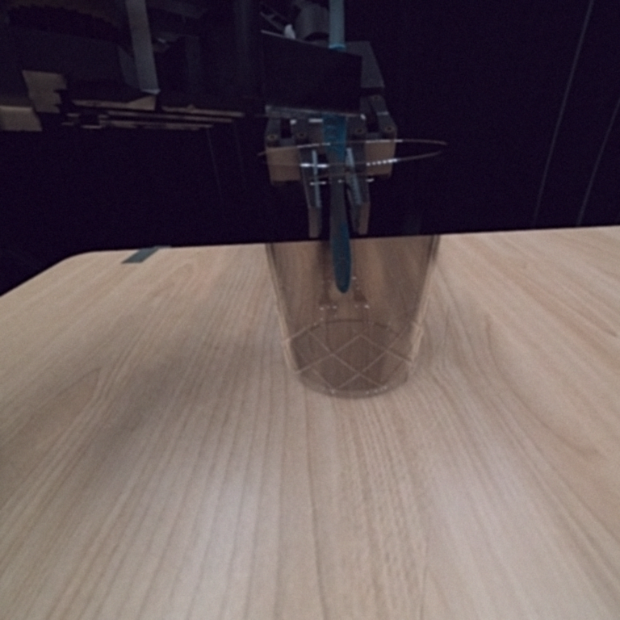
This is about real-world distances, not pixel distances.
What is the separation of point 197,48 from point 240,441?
0.522ft

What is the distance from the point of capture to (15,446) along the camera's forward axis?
0.143 metres

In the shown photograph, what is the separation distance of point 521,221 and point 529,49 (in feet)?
1.568

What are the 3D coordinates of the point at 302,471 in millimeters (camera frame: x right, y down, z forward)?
(-3, 60, 125)

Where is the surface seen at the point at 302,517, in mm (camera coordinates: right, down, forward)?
(-3, 68, 110)

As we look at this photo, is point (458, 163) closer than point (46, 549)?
No

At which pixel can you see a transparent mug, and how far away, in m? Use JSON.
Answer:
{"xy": [361, 219], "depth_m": 0.108}

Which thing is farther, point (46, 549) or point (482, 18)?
point (482, 18)

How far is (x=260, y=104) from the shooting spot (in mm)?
109

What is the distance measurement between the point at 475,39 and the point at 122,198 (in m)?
1.392

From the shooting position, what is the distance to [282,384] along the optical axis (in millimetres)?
165

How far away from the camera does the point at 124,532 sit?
0.361ft

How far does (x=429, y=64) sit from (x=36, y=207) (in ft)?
5.481

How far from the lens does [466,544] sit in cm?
10.1

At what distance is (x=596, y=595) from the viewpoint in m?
0.089

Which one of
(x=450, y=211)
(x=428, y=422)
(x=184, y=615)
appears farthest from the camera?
(x=450, y=211)

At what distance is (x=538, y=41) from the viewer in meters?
0.929

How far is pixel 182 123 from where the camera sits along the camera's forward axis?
0.467ft
